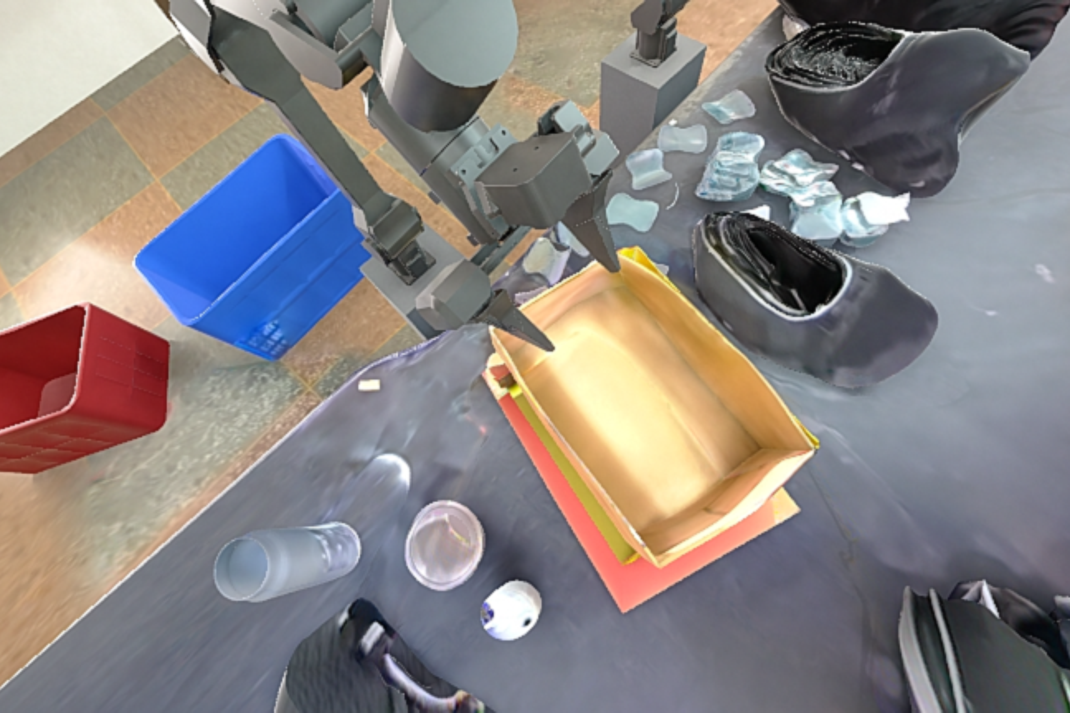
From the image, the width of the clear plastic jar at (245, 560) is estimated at 66 mm.
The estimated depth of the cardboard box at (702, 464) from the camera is 479 mm.
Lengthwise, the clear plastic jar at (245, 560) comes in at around 162 mm.
